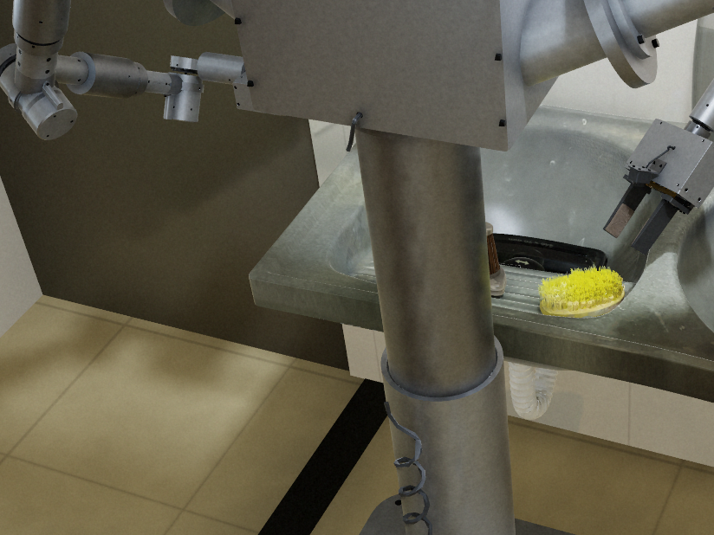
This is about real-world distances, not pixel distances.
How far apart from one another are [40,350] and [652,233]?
5.825 ft

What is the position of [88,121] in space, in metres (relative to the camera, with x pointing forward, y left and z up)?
(2.830, 0.562, 0.306)

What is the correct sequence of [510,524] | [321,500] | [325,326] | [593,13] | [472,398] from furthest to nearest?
[325,326], [321,500], [510,524], [472,398], [593,13]

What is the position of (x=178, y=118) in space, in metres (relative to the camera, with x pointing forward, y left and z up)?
(2.074, 0.274, 0.230)

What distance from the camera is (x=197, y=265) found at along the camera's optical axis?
116.40 inches

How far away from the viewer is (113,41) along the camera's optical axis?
2.653m

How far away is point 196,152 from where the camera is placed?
2.737 metres

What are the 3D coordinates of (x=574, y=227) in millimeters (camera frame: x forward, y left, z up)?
(2197, -363, 67)

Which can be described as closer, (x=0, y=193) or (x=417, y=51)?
(x=417, y=51)

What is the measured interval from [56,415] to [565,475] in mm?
1132

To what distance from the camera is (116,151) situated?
2847 millimetres

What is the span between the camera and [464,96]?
129.8cm

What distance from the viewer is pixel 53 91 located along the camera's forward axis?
5.657ft

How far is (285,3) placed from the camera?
1328mm

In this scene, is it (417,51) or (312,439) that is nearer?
(417,51)

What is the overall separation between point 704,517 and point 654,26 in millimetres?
1480

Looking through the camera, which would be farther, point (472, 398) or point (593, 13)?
point (472, 398)

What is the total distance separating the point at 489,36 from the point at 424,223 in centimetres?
28.3

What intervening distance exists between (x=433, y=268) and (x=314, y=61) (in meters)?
0.289

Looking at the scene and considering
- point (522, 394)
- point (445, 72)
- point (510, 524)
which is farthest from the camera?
point (522, 394)

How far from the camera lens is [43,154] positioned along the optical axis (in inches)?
116.72

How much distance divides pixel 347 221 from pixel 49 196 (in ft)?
3.983

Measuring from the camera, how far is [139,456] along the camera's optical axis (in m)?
2.815
